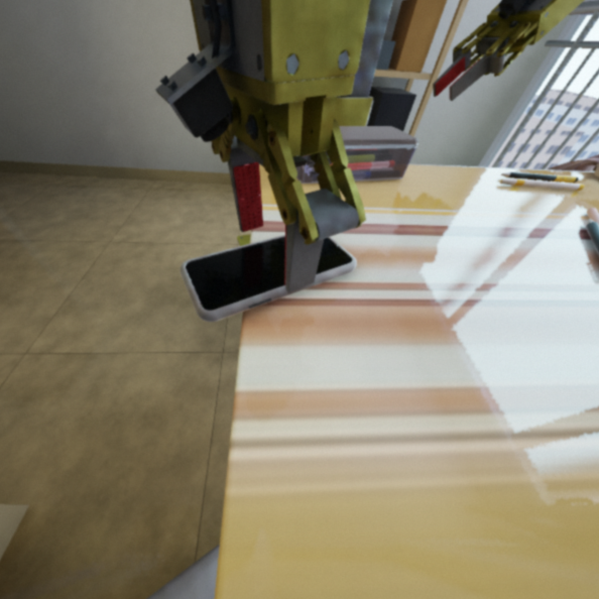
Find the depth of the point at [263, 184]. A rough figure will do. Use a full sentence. The distance between the lens and the point at [263, 184] is 0.36 metres.
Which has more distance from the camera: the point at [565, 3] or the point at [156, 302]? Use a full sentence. From the camera's viewpoint, the farther of the point at [156, 302] and the point at [565, 3] is the point at [156, 302].
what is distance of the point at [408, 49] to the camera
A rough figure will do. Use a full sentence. Looking through the camera, the point at [408, 49] is about 1.44 metres away.
